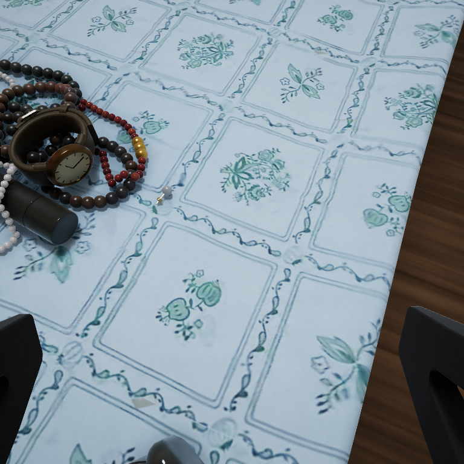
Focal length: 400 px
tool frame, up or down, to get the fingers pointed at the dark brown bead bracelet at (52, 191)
down

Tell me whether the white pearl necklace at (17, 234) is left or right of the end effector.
left

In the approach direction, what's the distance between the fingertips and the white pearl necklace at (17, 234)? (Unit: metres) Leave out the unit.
0.131

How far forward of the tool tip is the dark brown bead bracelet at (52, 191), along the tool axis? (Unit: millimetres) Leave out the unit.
156

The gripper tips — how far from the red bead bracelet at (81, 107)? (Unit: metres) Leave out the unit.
0.244

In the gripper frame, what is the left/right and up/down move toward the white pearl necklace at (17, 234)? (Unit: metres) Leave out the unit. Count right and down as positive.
[-0.121, 0.038]

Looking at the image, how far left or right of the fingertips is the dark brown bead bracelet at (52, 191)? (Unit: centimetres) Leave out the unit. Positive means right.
-10.7

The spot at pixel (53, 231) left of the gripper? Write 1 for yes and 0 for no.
1

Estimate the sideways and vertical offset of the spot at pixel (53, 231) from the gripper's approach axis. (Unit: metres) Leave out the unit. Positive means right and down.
[-0.095, 0.031]

